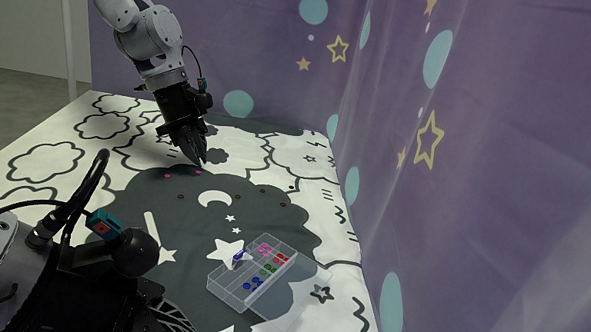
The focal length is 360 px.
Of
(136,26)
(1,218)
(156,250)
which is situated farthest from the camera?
(136,26)

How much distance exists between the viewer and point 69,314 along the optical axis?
0.768 ft

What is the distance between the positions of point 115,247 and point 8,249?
0.190 feet

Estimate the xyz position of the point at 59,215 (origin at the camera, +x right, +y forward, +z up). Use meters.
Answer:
(-0.145, 0.221, -0.031)

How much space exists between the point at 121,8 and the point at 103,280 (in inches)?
20.24

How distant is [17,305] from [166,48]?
0.506 meters

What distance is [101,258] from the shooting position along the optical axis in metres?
0.243

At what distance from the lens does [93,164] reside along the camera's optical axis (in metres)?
0.233

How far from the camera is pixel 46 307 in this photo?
22.5 centimetres

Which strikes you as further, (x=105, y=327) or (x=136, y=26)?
(x=136, y=26)

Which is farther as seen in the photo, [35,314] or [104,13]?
[104,13]

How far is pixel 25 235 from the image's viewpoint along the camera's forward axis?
228mm

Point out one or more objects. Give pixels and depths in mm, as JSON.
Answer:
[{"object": "clear storage box", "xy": [275, 300], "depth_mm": 464}]

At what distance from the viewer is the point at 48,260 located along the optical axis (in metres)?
0.233

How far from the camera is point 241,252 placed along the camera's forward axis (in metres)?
0.525

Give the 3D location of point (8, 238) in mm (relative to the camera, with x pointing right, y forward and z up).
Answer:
(-171, 215, -43)

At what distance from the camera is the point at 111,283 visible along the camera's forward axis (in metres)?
0.260

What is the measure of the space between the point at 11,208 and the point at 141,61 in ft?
1.782
